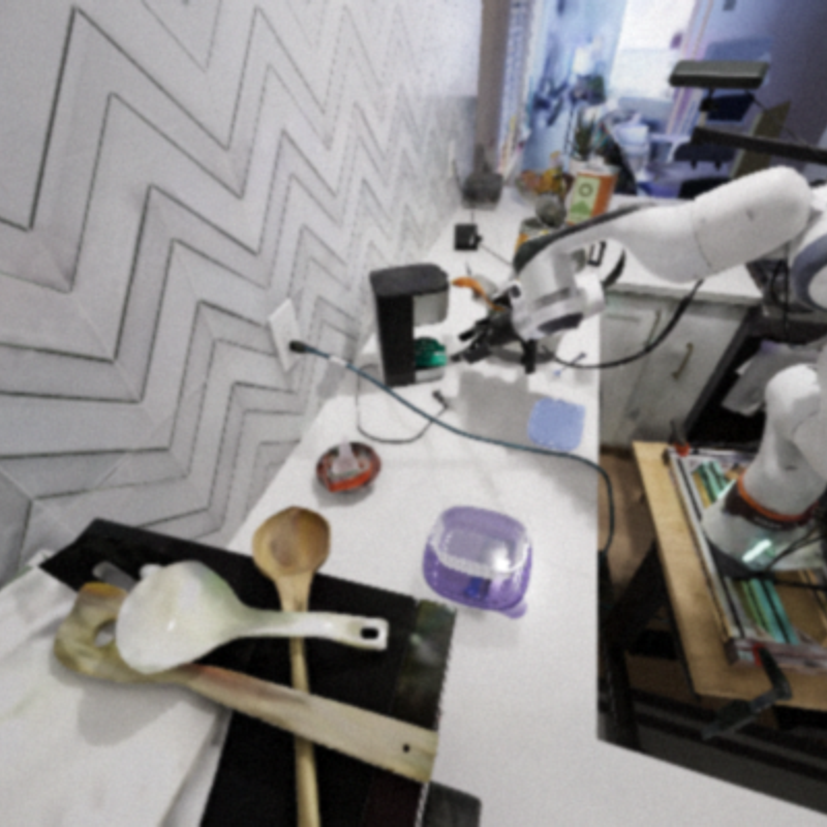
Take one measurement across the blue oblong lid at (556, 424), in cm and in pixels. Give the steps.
Real size ≈ 11.9 cm
Opposite edges: (529, 418), (582, 431)
Apparent size = √((582 - 529)² + (431 - 418)²) = 55 px
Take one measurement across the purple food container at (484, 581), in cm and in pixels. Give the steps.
Real size ≈ 15.8 cm
Opposite edges: (426, 580), (529, 582)
Apparent size = √((529 - 426)² + (582 - 580)²) = 103 px
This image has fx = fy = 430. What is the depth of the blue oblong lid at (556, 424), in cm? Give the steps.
Distance = focal length · real size / apparent size = 430 · 11.9 / 55 = 93.0 cm
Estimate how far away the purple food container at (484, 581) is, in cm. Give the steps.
Distance = focal length · real size / apparent size = 430 · 15.8 / 103 = 66.0 cm
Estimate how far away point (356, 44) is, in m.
0.868
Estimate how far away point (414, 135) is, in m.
1.279
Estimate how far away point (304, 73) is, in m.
0.726
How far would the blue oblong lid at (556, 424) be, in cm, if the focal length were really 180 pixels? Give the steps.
Distance = focal length · real size / apparent size = 180 · 11.9 / 55 = 38.9 cm
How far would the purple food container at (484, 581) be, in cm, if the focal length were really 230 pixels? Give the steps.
Distance = focal length · real size / apparent size = 230 · 15.8 / 103 = 35.3 cm
